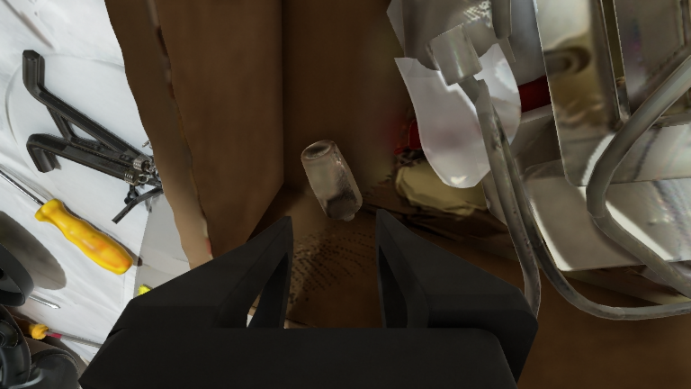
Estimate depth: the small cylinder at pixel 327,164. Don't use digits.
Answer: one hundred fifty-eight millimetres
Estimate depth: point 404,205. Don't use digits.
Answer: one hundred eighty-one millimetres
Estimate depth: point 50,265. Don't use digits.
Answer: three hundred sixty-one millimetres
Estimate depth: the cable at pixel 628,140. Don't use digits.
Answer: eighty-nine millimetres
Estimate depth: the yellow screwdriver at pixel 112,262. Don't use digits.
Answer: two hundred eighty-two millimetres
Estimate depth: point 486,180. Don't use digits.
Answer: one hundred forty-seven millimetres
